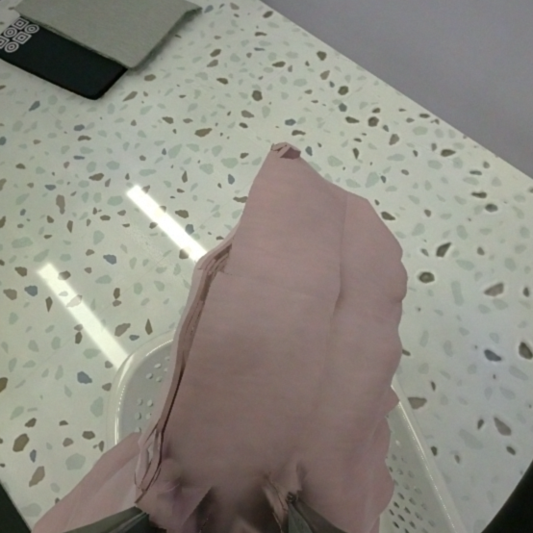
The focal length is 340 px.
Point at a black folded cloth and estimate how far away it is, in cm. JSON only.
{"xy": [87, 80], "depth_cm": 52.0}
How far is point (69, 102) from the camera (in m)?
0.528
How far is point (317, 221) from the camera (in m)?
0.131
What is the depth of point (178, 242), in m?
0.444
